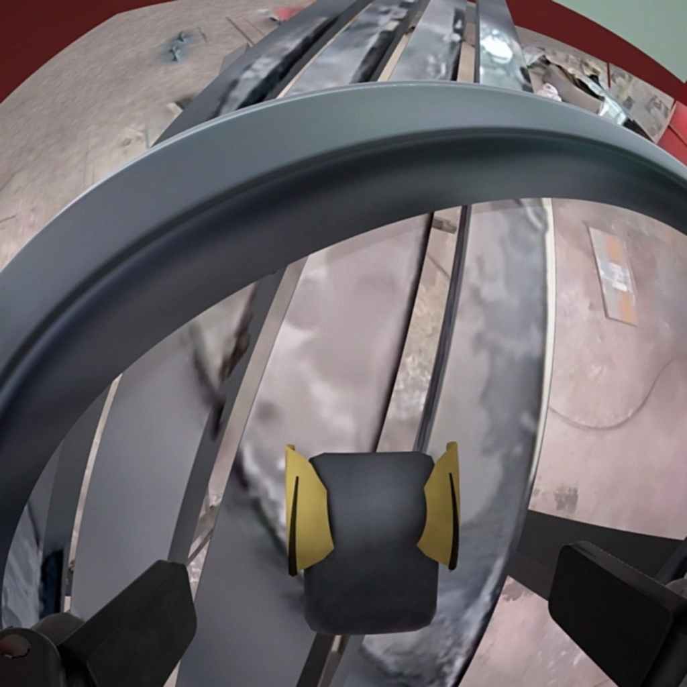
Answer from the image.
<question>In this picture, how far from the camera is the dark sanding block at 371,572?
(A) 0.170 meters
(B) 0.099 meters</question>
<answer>(B) 0.099 meters</answer>
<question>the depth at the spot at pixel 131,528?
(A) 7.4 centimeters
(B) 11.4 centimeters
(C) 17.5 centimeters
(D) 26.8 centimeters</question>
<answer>(B) 11.4 centimeters</answer>
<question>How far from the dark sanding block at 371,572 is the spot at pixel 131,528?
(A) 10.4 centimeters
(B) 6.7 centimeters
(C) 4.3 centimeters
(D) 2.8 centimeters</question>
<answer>(A) 10.4 centimeters</answer>
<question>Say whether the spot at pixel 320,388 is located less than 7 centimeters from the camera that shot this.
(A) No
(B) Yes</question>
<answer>(A) No</answer>
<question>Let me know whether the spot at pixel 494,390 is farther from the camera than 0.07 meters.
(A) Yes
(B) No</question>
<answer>(A) Yes</answer>
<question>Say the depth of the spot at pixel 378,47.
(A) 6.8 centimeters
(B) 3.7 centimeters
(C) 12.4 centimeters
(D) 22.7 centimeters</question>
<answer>(D) 22.7 centimeters</answer>
